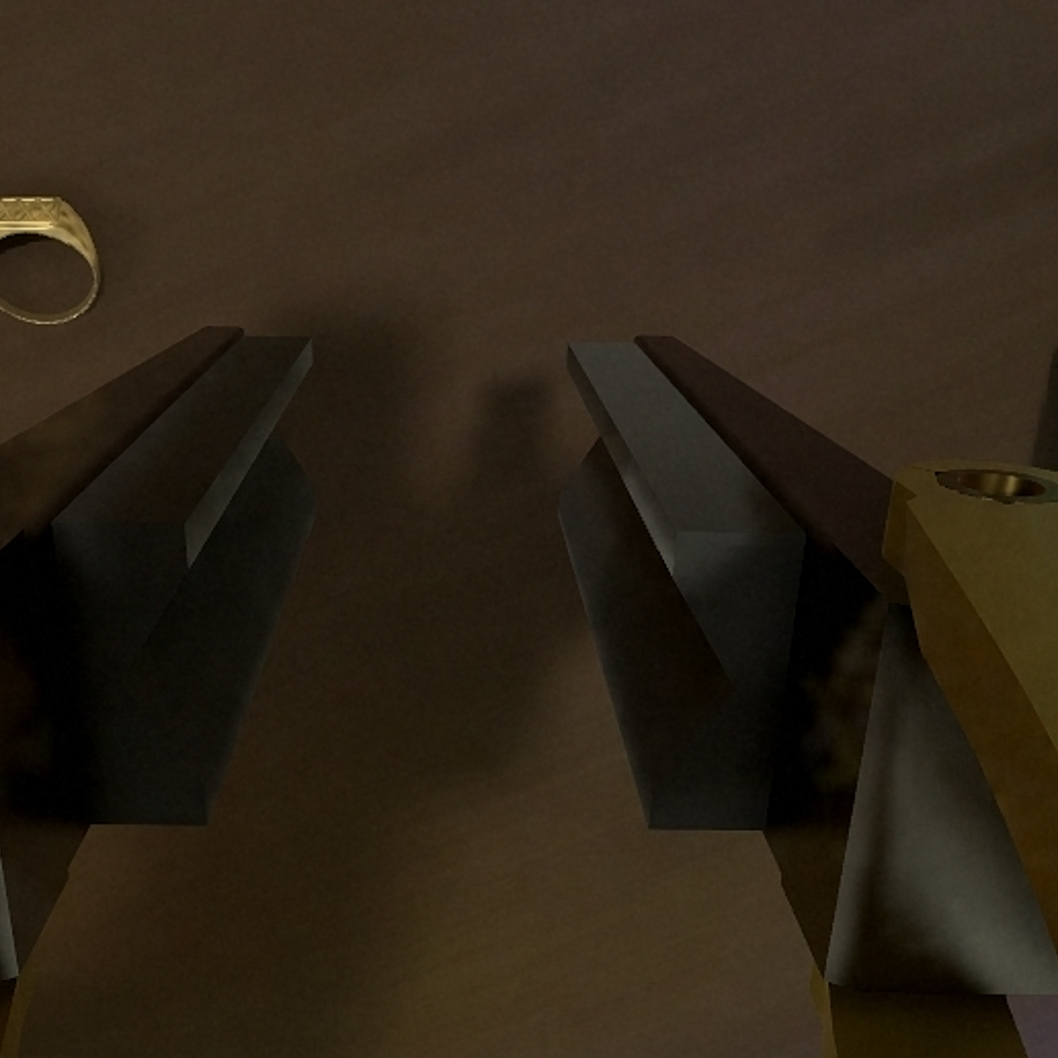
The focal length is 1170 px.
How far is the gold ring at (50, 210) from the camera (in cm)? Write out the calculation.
Physical span ~ 2.1 cm
Edge pixels: (36, 197), (36, 323)
Span in pixels = 323 - 197 = 126 px
Depth = focal length * physical span / span in pixels = 1170 * 2.1 / 126 = 19.5 cm
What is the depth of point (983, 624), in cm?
4.0
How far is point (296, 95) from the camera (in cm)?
18.6
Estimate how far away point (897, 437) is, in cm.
24.6
